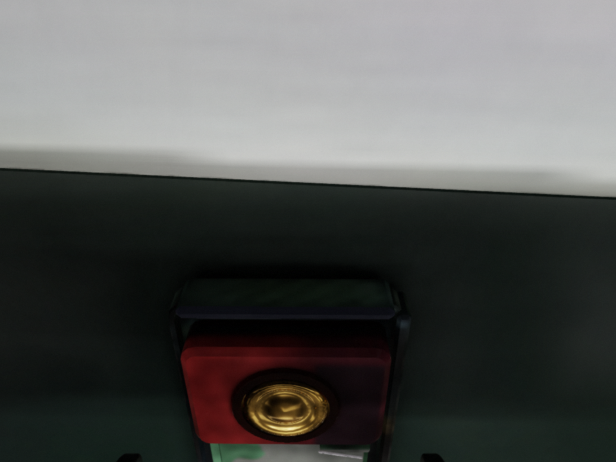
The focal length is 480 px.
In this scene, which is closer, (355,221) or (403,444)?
(355,221)

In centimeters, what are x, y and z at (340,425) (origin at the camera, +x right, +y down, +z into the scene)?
(0.8, 4.8, 11.7)

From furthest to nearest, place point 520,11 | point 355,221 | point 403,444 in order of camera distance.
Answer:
point 403,444 > point 355,221 > point 520,11

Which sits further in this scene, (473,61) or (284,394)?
(284,394)

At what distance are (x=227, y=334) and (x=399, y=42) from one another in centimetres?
7.1

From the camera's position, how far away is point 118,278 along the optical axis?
0.378 feet

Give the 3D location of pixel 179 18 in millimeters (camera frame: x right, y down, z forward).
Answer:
(-23, -37, 85)

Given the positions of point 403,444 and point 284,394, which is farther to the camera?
point 403,444

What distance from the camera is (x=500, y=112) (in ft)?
0.305

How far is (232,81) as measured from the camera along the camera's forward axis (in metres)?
0.090

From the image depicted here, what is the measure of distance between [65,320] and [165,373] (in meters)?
0.030

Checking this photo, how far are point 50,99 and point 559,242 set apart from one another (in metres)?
0.111

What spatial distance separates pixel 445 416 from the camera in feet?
0.461

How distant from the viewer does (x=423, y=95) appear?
91 mm

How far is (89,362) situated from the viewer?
130 millimetres

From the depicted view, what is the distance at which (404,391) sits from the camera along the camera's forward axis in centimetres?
13.5

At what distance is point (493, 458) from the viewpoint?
151 millimetres

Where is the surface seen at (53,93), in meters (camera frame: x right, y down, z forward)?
(-0.048, -0.026, 0.092)

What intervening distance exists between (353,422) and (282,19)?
9.1 centimetres

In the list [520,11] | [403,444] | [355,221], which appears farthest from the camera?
[403,444]

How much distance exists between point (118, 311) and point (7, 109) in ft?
0.173

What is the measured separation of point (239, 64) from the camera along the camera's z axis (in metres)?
0.089
